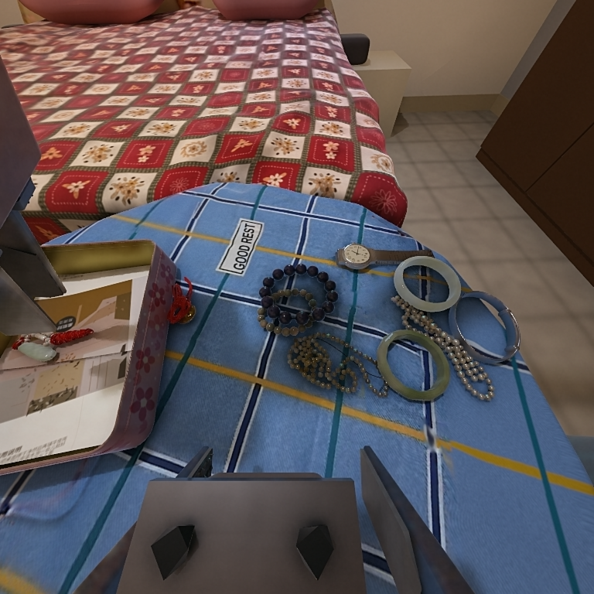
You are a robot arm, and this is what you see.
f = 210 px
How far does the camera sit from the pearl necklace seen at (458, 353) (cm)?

20.1 cm.

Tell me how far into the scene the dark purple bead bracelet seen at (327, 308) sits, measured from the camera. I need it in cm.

22.2 cm.

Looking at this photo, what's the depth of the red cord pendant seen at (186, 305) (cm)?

23.6 cm.

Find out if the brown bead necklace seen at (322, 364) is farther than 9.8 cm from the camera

Yes.

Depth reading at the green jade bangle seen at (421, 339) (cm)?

20.7 cm.

